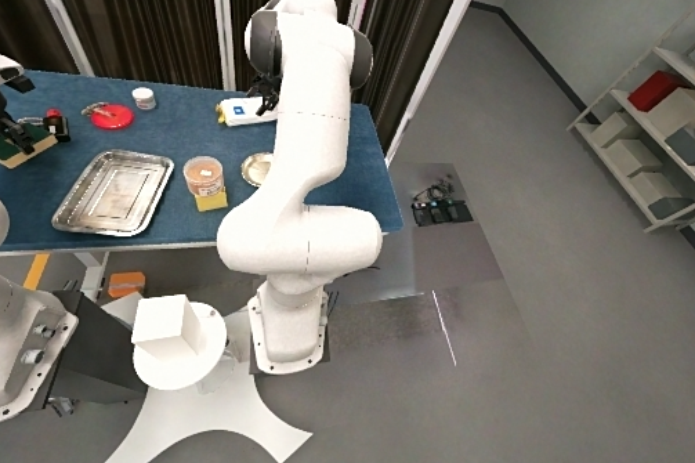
What is the width of the silver metal tray in mm? Write numbers in words.
One hundred ninety-nine millimetres
How far away from the viewer does the silver metal tray sit in mm? Write numbers in words.
Seven hundred seventy-three millimetres
